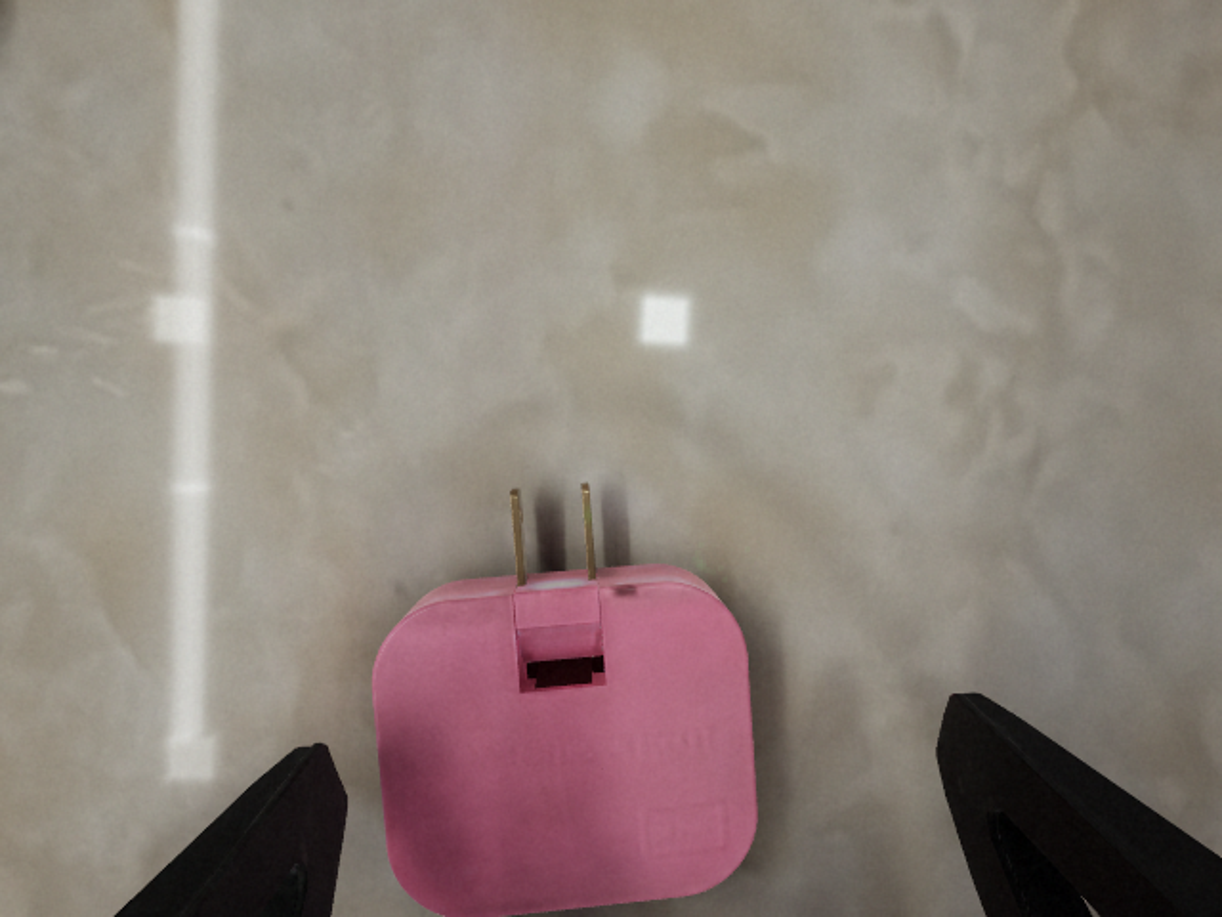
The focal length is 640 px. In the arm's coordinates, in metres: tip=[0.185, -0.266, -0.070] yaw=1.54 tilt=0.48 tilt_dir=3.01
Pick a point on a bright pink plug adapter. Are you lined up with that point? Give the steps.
Bright pink plug adapter: at (472, 732)
Where the gripper would land: (627, 715)
Error right in the picture ~ -0.026 m
Error up in the picture ~ 0.000 m
Picture right, in the arm's axes = (cos(yaw), sin(yaw)) = (cos(1.54), sin(1.54)) = (0.031, 1.000)
Picture up, in the arm's axes = (-sin(yaw), cos(yaw)) = (-1.000, 0.031)
Move = error right * picture right + error up * picture up = -0.026 * (0.031, 1.000) + 0.000 * (-1.000, 0.031) = (-0.001, -0.026) m
Goal = tip + move = (0.185, -0.266) + (-0.001, -0.026) = (0.184, -0.292) m
Length of the move = sqrt((-0.001)**2 + (-0.026)**2) = 0.026 m
Lined up (within 0.02 m)? 0.026 >= 0.02, so no
